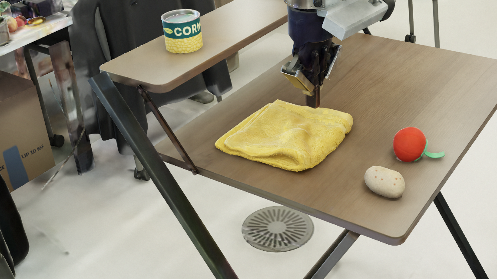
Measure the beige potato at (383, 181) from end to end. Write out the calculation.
Physical span ≈ 6.1 cm
Edge pixels: (364, 175), (404, 188)
Apparent span = √((404 − 364)² + (188 − 175)²) = 42 px
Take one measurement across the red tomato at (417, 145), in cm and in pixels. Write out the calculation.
Physical span ≈ 4.8 cm
Edge pixels: (415, 127), (419, 158)
Apparent span = √((419 − 415)² + (158 − 127)²) = 31 px
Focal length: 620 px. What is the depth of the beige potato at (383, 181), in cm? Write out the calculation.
Distance from the camera = focal length × physical span ÷ apparent span = 620 × 6.1 ÷ 42 = 90.0 cm
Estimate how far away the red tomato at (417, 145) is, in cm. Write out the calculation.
Distance from the camera = focal length × physical span ÷ apparent span = 620 × 4.8 ÷ 31 = 96.0 cm
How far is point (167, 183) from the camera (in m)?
1.006
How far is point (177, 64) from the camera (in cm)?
100.4
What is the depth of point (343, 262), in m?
1.800
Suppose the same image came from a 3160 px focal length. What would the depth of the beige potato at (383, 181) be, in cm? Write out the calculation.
Distance from the camera = focal length × physical span ÷ apparent span = 3160 × 6.1 ÷ 42 = 459.0 cm
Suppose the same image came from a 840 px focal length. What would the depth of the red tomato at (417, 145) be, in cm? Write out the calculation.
Distance from the camera = focal length × physical span ÷ apparent span = 840 × 4.8 ÷ 31 = 130.1 cm
